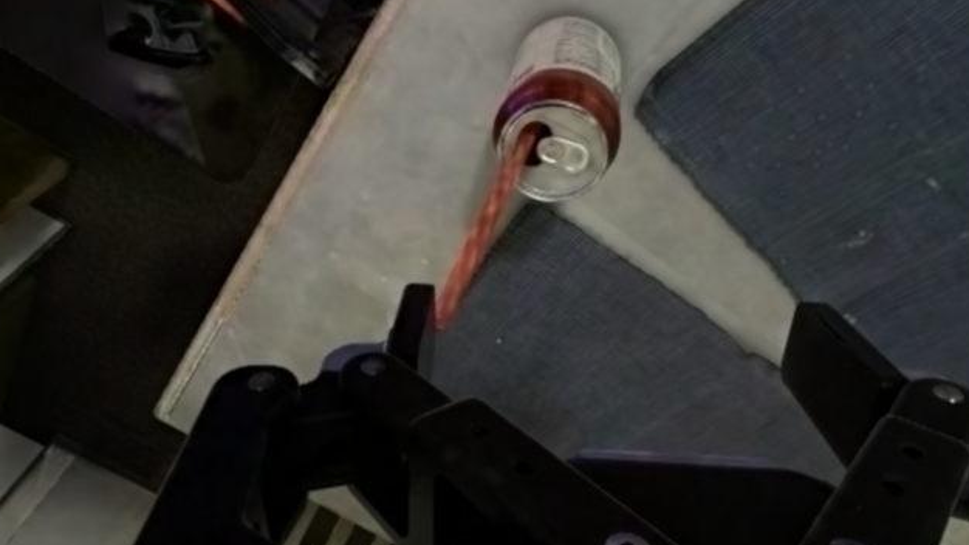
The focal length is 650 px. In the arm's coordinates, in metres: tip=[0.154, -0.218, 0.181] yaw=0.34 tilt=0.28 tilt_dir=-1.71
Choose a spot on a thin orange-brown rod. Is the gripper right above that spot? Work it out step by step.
Thin orange-brown rod: at (451, 298)
Where the gripper would land: (617, 8)
Offset right in the image ≈ -0.056 m
Offset up in the image ≈ -0.062 m
Image right, in the arm's axes = (cos(yaw), sin(yaw)) = (cos(0.34), sin(0.34)) = (0.943, 0.333)
Image up, in the arm's axes = (-sin(yaw), cos(yaw)) = (-0.333, 0.943)
Move = offset right × image right + offset up × image up = -0.056 × (0.943, 0.333) + (-0.062) × (-0.333, 0.943) = (-0.032, -0.077) m
Goal = tip + move = (0.154, -0.218) + (-0.032, -0.077) = (0.122, -0.295) m
Distance to move = √((-0.032)² + (-0.077)²) = 0.083 m
Lined up (within 0.02 m)? 0.083 ≥ 0.02, so no
